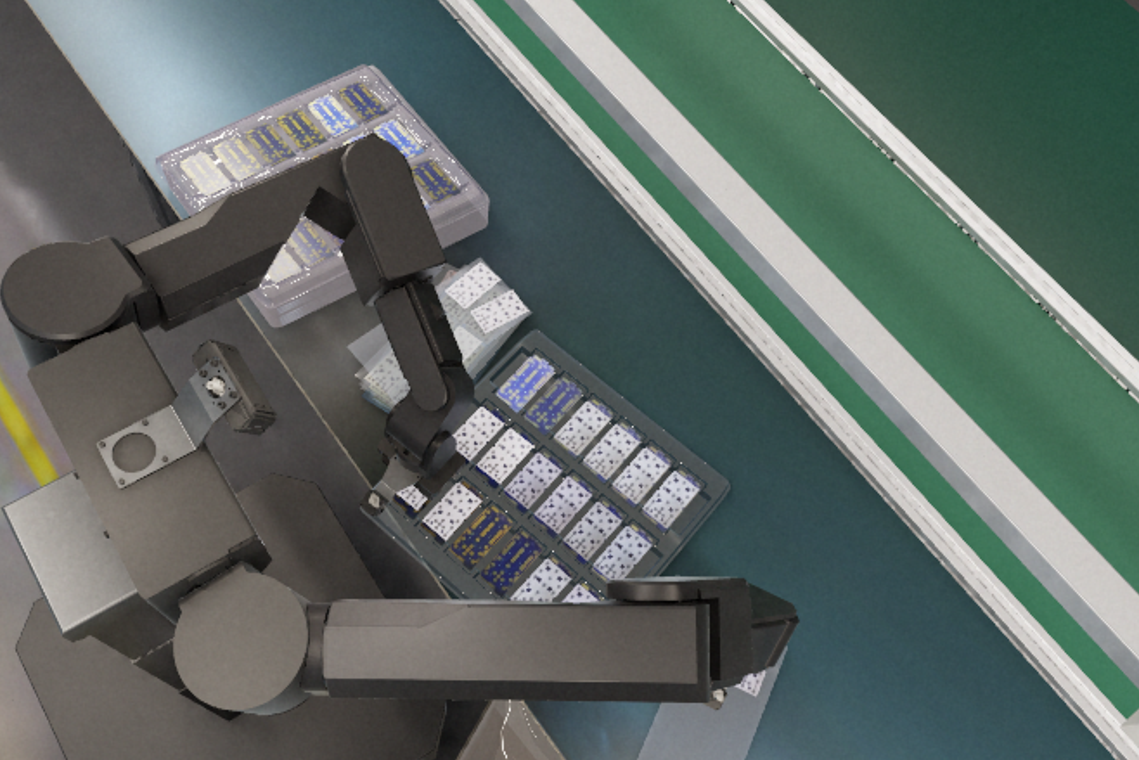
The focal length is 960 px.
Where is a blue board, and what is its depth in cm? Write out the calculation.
Position in the image: (506, 560)
Edges: (489, 586), (533, 538)
Size in the image = √((533 − 489)² + (586 − 538)²) = 65 px
Actual size ≈ 9.0 cm
Distance from the camera = focal length × actual size ÷ size in the image = 960 × 9.0 ÷ 65 = 132.9 cm
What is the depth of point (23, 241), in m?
2.30
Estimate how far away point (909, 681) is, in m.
1.30
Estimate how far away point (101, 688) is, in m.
1.69
